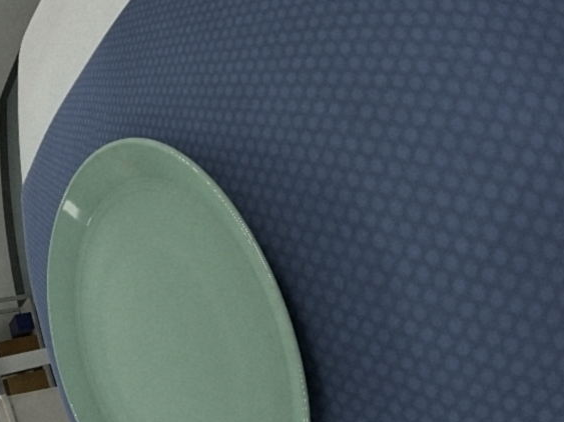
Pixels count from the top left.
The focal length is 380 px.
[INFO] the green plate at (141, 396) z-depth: 17.3 cm.
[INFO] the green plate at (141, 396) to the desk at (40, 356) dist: 159.4 cm.
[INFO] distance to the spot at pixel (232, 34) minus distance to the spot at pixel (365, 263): 3.5 cm.
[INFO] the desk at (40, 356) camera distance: 132.5 cm.
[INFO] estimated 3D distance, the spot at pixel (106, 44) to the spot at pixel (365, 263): 20.6 cm.
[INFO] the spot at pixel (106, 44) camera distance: 20.7 cm.
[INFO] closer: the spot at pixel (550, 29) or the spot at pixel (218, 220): The spot at pixel (550, 29).
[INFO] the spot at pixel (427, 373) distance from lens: 9.4 cm.
